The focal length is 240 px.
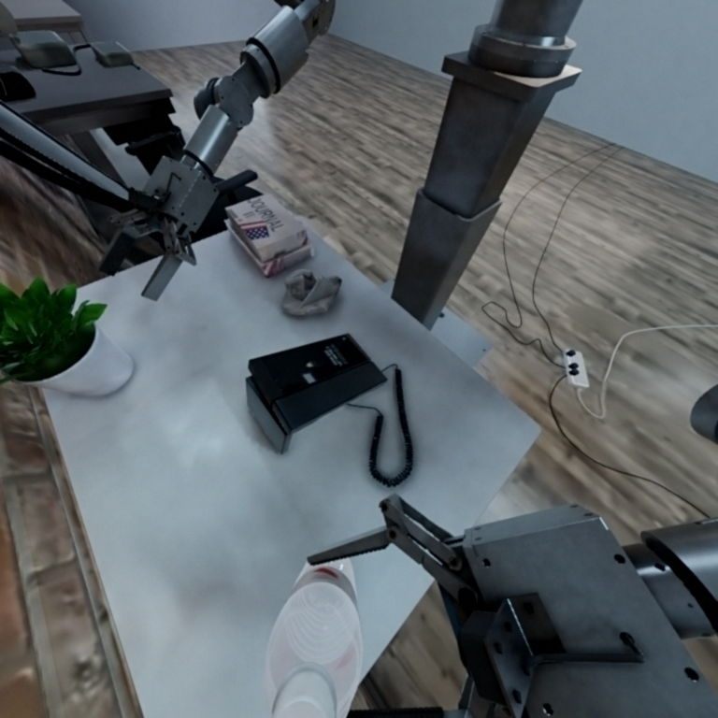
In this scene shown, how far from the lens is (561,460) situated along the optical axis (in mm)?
1117

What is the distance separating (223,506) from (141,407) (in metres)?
0.219

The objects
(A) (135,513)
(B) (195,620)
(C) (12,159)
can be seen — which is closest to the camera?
(B) (195,620)

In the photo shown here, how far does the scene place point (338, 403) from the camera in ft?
1.114

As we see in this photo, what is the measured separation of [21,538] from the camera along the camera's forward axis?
0.851 ft

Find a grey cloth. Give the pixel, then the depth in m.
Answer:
[317, 299], 0.472 m

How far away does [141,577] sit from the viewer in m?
0.294

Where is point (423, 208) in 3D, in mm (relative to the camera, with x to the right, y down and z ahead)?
(136, -321, 503)

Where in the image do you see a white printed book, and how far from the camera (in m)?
(281, 227), 0.523 m

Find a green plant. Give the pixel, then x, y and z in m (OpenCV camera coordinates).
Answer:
(64, 347), at (-0.417, -0.017, 0.335)

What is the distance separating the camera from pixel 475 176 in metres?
0.407

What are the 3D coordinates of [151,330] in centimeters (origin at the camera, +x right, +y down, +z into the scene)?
(-40.2, -5.5, 46.0)

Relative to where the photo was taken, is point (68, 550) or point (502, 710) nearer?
point (502, 710)

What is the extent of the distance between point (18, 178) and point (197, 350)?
55.98 inches

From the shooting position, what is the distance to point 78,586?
27.3 cm

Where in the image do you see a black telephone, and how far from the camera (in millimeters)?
[261,397], 325 millimeters

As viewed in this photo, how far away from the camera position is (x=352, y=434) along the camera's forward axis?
389mm

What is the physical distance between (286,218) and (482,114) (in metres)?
0.399

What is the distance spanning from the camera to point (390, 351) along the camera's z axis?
1.533 feet

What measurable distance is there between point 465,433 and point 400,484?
139mm

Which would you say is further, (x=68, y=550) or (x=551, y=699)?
(x=68, y=550)
